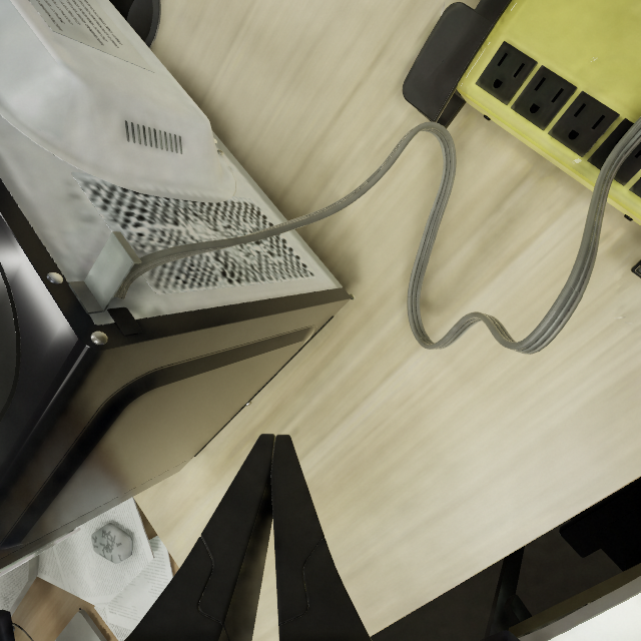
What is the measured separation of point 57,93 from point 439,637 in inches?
61.48

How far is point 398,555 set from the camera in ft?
1.362

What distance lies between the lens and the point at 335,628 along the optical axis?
0.081 metres

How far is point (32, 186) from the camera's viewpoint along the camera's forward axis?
220mm

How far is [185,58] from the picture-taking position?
18.13 inches

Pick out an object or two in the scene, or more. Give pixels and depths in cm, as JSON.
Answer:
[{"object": "gray cord", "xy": [535, 339], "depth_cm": 20.3}]

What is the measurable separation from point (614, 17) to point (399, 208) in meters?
0.172

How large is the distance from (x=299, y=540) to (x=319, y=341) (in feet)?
1.083

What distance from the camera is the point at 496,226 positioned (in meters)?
0.338

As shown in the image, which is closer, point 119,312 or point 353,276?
point 119,312

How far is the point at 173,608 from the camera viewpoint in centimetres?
8.5

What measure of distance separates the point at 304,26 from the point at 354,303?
0.241m

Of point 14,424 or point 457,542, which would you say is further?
point 457,542

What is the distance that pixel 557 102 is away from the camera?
0.273m

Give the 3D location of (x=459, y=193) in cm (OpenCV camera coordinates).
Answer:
(10.5, -9.6, 34.7)

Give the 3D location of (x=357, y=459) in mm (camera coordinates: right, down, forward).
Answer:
(34, 128, 423)

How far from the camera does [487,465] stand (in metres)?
0.364

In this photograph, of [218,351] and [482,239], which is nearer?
[218,351]
